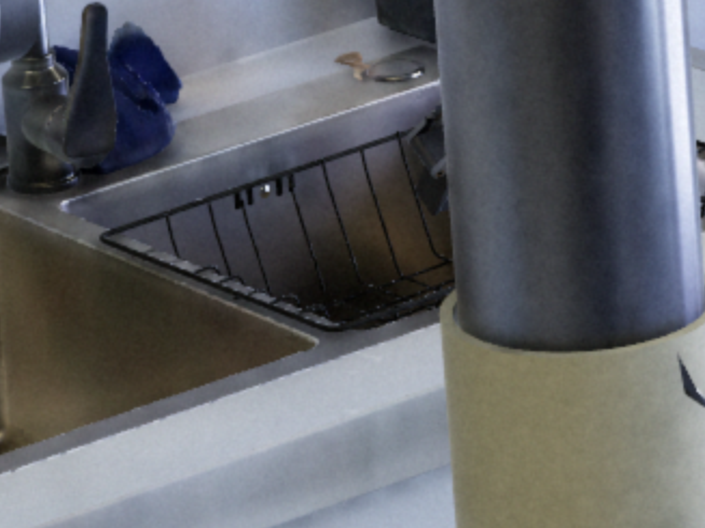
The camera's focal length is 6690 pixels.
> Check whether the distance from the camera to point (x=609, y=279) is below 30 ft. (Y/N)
Y.
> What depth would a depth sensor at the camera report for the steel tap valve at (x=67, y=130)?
14.1 ft.
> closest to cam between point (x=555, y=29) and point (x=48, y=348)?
Point (x=555, y=29).
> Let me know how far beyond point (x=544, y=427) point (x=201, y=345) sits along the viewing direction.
1.9 ft.
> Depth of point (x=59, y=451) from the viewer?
12.9 ft.
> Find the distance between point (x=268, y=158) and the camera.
14.6 ft.
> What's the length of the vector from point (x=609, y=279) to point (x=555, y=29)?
0.5 ft.
